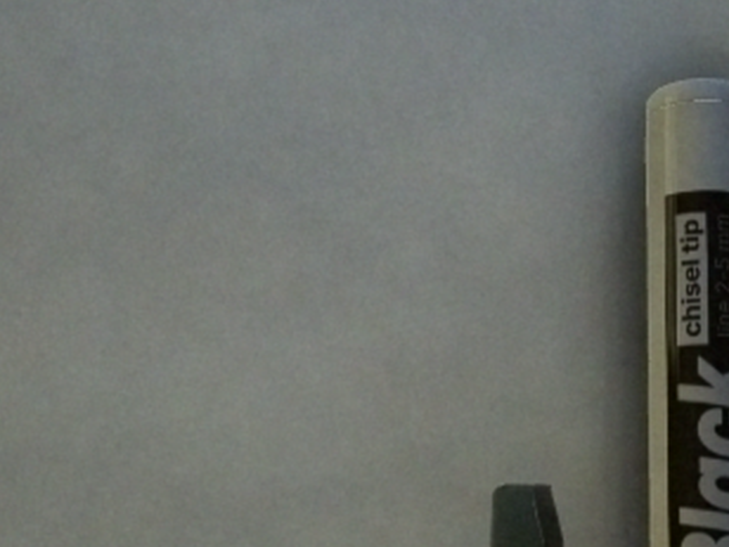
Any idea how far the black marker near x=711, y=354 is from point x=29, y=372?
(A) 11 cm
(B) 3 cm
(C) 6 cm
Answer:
A
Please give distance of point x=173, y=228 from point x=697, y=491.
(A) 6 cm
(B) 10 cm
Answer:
B
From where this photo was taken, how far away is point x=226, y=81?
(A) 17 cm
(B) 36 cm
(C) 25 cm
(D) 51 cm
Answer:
C
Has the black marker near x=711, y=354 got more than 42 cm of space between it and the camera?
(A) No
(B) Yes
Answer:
A
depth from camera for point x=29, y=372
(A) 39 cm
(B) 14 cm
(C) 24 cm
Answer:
C
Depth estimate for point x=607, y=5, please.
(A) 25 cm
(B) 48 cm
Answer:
A
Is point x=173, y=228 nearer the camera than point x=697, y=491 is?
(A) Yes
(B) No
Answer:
B
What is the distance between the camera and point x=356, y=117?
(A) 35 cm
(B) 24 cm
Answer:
B
